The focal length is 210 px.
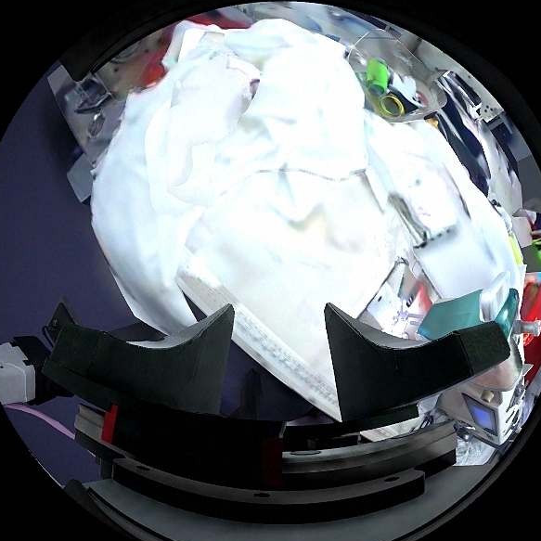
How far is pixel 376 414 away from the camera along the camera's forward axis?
59 mm

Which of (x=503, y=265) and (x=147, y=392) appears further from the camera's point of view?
(x=503, y=265)

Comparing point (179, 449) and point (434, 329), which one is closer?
point (179, 449)

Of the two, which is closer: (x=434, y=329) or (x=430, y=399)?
(x=434, y=329)

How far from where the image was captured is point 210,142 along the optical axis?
235 millimetres

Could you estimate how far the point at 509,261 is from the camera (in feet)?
0.580

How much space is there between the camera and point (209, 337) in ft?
0.322

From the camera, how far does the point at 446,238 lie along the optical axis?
10.68 inches

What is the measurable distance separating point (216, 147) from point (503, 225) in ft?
1.653

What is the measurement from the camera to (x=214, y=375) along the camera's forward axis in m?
0.102

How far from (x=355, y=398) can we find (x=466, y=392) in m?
0.278

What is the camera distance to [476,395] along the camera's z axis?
0.484 feet

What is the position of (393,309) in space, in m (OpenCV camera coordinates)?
(0.220, 0.069, 0.325)

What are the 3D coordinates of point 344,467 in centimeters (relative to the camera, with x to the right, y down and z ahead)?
(1.2, 3.2, 2.1)

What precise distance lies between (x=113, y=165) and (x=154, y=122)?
0.110m

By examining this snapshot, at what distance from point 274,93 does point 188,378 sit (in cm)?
35.2

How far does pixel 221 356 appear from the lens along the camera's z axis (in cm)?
11.5

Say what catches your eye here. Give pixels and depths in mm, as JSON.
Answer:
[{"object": "white cloth", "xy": [418, 184], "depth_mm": 290}, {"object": "green thread spool", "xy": [379, 69], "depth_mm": 258}]
